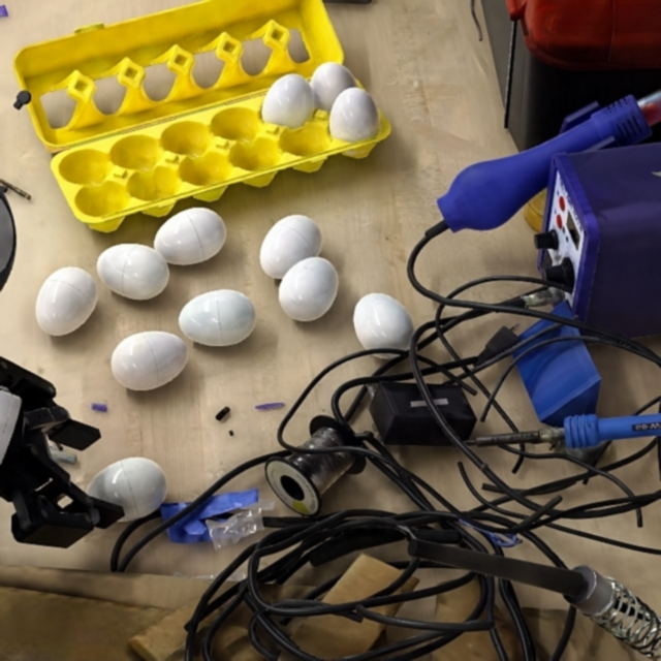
Prompt: So how far is the white egg at (311,291) from point (45,599)?
Response: Approx. 0.3 meters

Prompt: So how far is point (252,496) from the blue hot air gun handle at (483,184)?
Response: Approx. 0.3 meters

Prompt: So how far is point (614,367) from point (272,326)?
Response: Approx. 0.3 meters

Prompt: So how far is point (516,506) from point (259,411)?
Response: Approx. 0.2 meters

Prompt: Give me the depth of the blue hot air gun handle at (483,184).
Response: Approx. 1.5 meters

Prompt: Estimate depth: point (516,506).
Response: Approx. 1.4 meters

Prompt: the depth at the white egg at (311,291)?
Response: Approx. 1.5 meters

